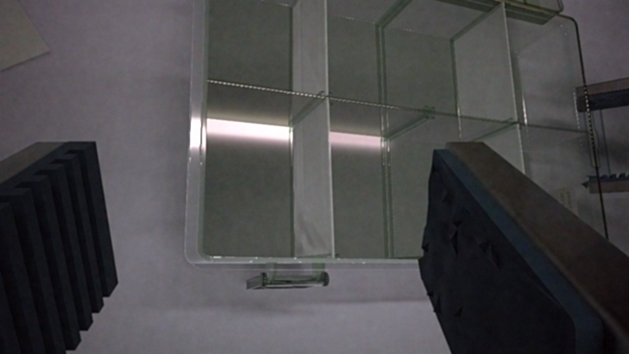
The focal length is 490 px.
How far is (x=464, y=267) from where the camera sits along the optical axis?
56 millimetres

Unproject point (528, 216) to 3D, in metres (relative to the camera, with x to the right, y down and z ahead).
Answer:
(0.021, 0.004, 0.048)

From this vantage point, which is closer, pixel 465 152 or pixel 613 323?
pixel 613 323

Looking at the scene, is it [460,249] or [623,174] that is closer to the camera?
[460,249]

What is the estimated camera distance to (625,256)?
4.1cm

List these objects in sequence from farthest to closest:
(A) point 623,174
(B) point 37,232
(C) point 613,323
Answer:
(A) point 623,174
(B) point 37,232
(C) point 613,323

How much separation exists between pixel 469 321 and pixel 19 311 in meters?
0.049

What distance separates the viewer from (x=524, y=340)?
0.135 feet

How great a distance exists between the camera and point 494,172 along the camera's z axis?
0.197ft

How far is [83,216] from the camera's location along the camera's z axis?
0.067 metres

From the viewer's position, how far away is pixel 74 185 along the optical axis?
65mm

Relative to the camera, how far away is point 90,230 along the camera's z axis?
2.73 inches

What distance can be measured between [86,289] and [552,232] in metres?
0.059

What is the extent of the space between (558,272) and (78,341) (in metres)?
0.059

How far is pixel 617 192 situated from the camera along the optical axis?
25.0 cm

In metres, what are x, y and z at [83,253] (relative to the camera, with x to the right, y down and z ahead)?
(-0.032, 0.011, 0.069)

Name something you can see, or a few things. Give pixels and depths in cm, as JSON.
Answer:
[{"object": "divider", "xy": [309, 207], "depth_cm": 20.3}]
